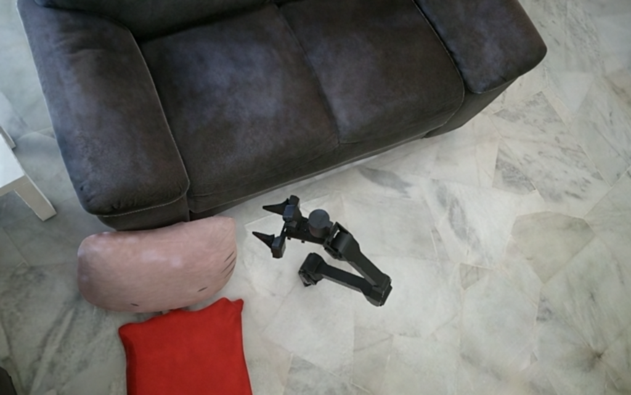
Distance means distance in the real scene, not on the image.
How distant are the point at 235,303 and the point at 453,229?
881 millimetres

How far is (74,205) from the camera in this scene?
71.31 inches

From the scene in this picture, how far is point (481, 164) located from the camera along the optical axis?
86.13 inches

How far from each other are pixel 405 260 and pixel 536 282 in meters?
0.531

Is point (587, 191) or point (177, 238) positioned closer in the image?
point (177, 238)

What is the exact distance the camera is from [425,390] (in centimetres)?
183.4

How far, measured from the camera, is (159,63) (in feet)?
5.093

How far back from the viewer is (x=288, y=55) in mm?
1634

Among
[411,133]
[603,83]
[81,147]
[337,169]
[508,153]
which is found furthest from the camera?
[603,83]

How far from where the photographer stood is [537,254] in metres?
2.098

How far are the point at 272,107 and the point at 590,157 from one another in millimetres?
1517

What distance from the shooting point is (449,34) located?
1754mm

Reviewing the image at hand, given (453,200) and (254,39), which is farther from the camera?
(453,200)

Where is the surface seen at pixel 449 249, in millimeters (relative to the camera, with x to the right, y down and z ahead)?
(511, 199, 2030)

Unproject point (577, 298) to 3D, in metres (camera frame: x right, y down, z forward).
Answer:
(1.015, 0.391, 2.067)

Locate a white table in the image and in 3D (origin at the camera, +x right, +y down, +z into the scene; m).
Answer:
[8, 178], at (-0.837, -0.051, 1.454)

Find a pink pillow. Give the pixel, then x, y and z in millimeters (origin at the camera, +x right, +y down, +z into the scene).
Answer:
(195, 261), at (-361, 193, 1598)

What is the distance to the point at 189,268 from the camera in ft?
5.266

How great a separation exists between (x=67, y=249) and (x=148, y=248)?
1.295 ft
